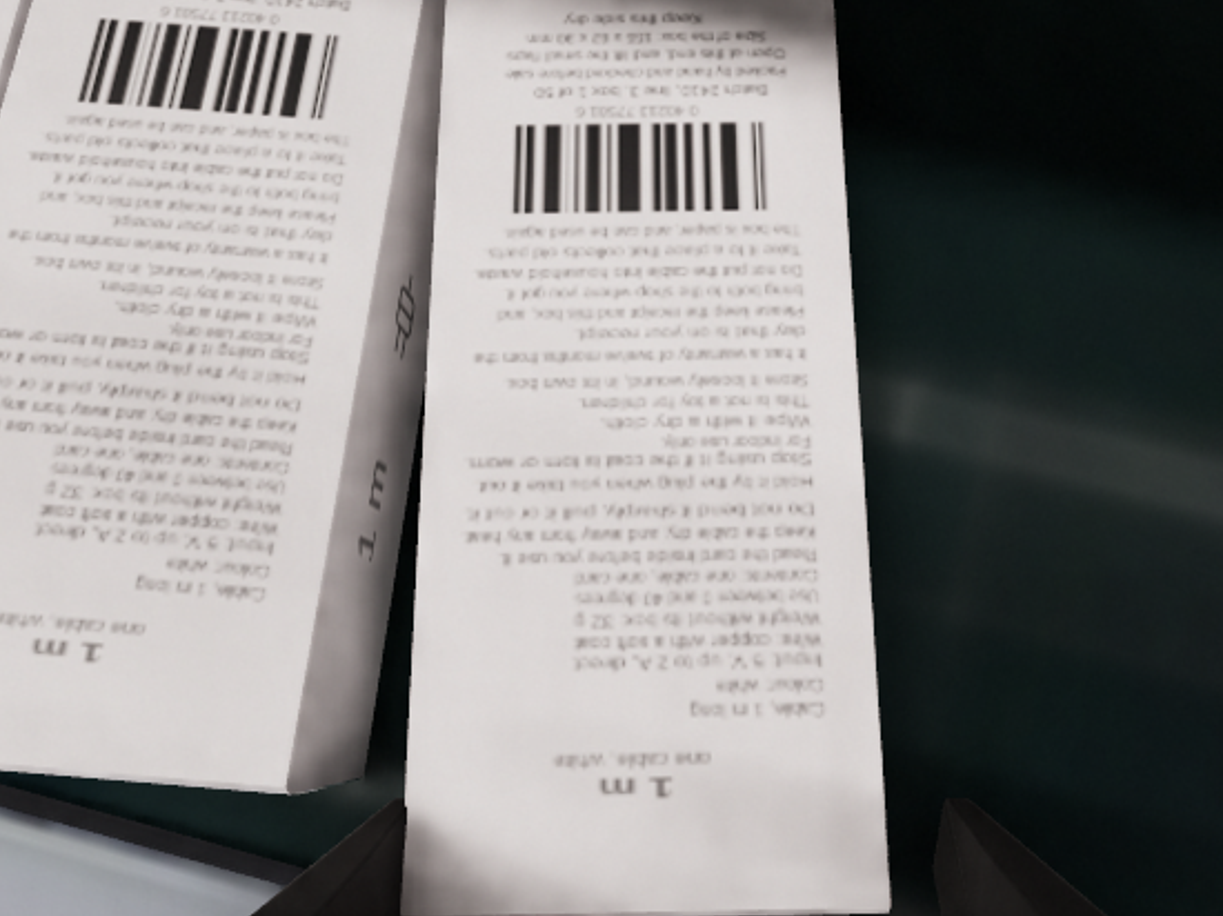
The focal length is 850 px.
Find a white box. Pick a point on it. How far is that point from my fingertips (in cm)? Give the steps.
Where the fingertips would meet: pixel (681, 833), depth ≈ 11.7 cm
White box: pixel (634, 336), depth ≈ 12.4 cm
Forward = object depth − fingertip depth = 12.4 − 11.7 = 0.7 cm
Right of the fingertips ≈ -0.7 cm
Down from the fingertips ≈ -6.9 cm
Total distance = √(forward² + right² + down²) = √(0.7² + (-0.7)² + (-6.9)²) = 7.0 cm
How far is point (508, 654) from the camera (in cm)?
11.4
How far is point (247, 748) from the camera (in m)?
0.111
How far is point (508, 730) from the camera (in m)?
0.112
